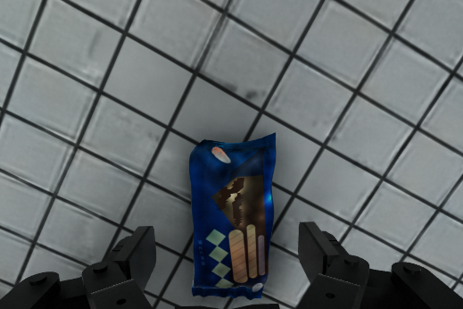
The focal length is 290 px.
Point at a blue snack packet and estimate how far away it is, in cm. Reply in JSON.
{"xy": [238, 189], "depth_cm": 17.0}
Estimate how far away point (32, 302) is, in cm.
8.6
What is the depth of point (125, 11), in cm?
16.6
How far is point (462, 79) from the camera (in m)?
0.179
